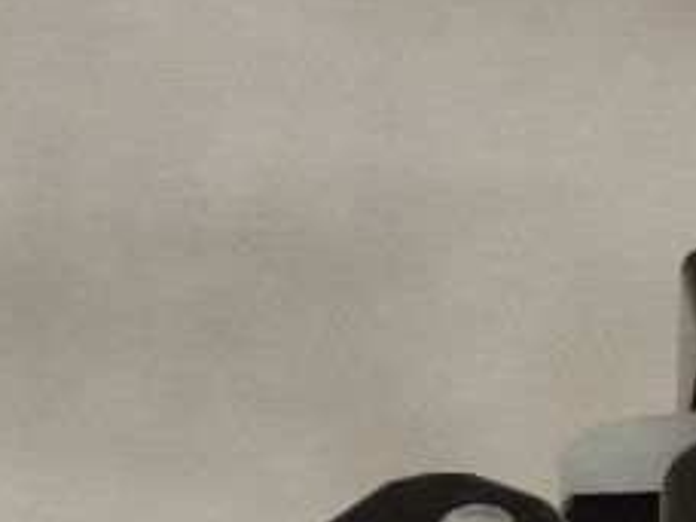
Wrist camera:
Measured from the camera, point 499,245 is 0.221m away.
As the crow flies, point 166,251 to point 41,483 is 0.039m.
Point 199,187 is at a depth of 0.216m.
